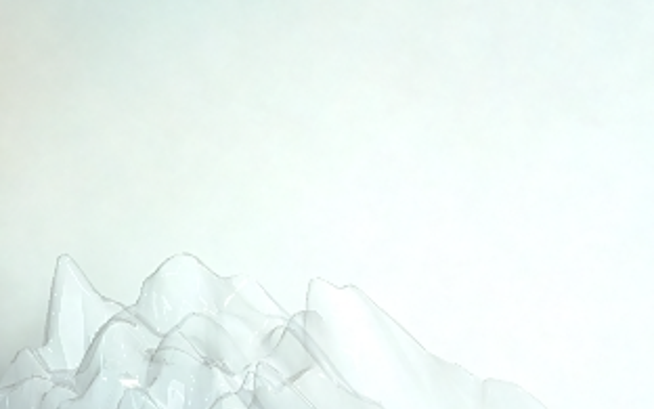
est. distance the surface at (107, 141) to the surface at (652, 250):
14 centimetres
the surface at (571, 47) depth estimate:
74 centimetres
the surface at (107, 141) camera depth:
68 centimetres
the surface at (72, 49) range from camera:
70 centimetres
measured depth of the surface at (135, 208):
67 centimetres
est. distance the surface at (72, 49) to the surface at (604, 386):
16 centimetres
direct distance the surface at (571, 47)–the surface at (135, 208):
14 centimetres
